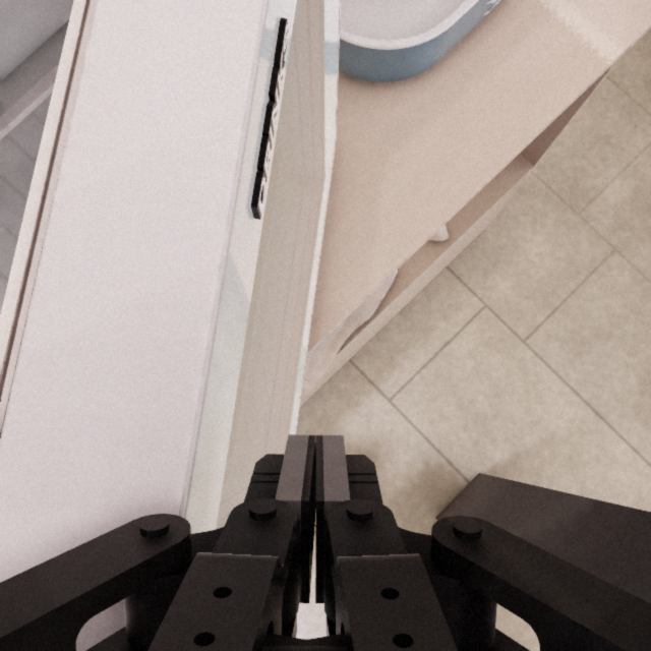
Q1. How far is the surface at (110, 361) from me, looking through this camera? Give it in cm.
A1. ~12.9 cm

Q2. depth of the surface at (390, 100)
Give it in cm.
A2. ~63.8 cm

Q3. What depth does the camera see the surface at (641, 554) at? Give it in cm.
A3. ~62.9 cm

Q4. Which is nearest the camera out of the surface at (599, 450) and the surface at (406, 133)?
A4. the surface at (406, 133)

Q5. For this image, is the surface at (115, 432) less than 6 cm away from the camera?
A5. nope

